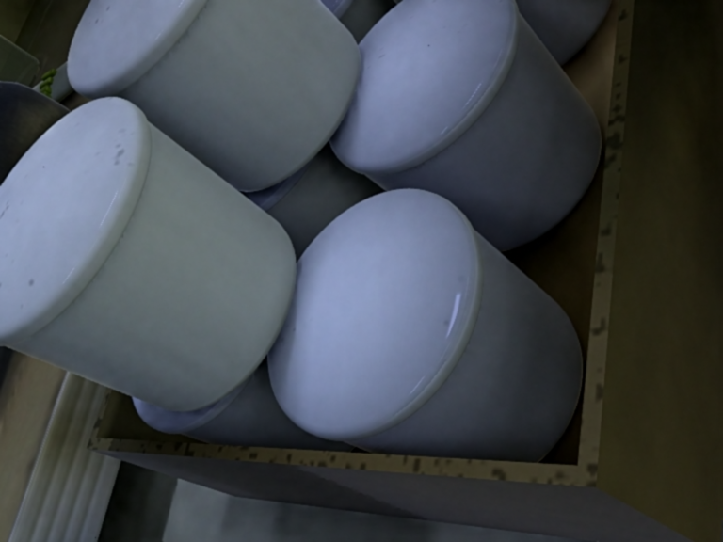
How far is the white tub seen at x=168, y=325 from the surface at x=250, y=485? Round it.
11 cm
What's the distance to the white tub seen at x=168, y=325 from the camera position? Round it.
The depth is 24 cm.
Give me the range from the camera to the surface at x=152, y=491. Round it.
44 cm or so.
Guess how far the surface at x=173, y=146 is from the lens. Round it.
26 cm.
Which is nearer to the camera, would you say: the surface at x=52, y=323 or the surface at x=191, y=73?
The closer one is the surface at x=52, y=323.
